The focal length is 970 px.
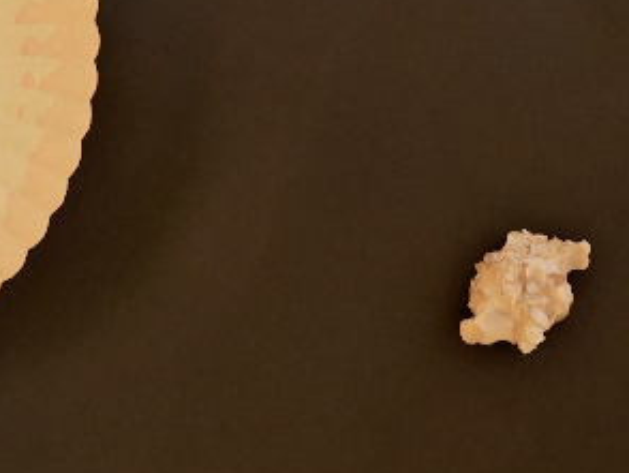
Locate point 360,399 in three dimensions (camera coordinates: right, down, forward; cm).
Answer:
(1.3, 4.7, 27.9)

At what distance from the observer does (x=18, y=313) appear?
279 millimetres

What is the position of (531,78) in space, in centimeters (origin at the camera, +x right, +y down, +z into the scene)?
(6.3, -4.6, 28.0)

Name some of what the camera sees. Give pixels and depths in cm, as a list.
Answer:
- crumpled tissue [508, 279]: 25.7 cm

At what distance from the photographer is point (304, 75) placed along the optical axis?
28.1cm

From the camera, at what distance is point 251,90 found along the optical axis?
11.04 inches

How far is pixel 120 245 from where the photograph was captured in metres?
0.280

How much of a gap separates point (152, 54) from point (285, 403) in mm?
107

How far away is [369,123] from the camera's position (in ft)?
0.920

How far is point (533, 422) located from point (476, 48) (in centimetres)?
10.9

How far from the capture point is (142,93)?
28.1cm

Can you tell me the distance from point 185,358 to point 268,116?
0.073 meters

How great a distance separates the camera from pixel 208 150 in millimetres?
280

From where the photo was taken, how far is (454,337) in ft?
0.916
